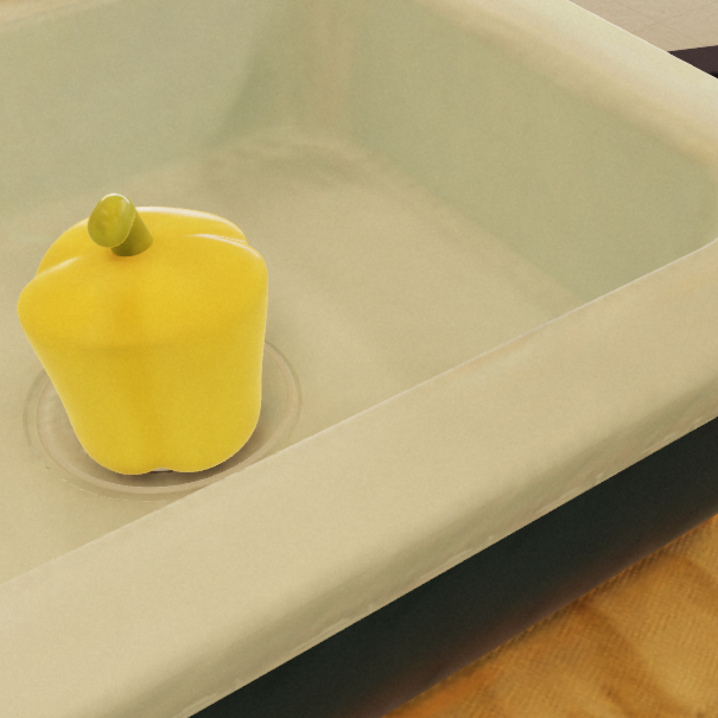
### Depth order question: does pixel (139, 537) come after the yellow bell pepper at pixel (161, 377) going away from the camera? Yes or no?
No.

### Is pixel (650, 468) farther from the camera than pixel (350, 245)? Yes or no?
No.

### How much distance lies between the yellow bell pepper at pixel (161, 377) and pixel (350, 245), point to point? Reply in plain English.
~10.2cm

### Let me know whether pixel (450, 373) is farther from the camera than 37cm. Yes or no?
No.

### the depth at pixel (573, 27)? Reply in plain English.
30.2cm, roughly.

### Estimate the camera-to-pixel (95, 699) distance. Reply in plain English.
It's 16.1cm away.

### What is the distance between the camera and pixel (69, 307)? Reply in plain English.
Maybe 24.6cm.

